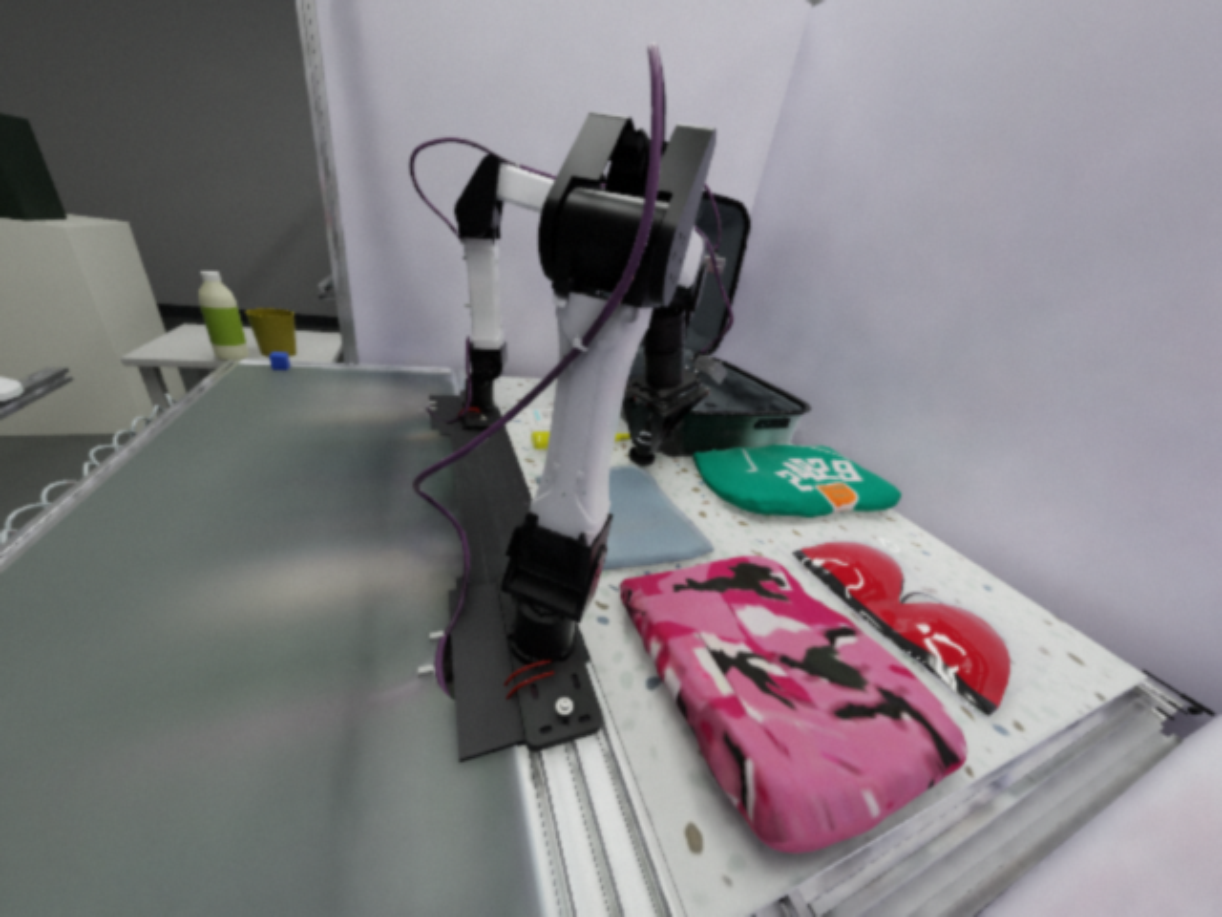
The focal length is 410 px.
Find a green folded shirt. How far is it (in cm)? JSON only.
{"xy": [772, 467], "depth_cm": 81.2}
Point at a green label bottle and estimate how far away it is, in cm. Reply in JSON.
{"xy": [222, 335], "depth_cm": 93.2}
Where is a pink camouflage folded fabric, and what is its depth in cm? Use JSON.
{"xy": [829, 709], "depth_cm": 36.6}
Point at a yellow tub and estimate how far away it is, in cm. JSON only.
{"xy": [272, 337], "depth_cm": 99.5}
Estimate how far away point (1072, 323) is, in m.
0.617
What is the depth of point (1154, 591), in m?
0.554
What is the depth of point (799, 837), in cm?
28.8
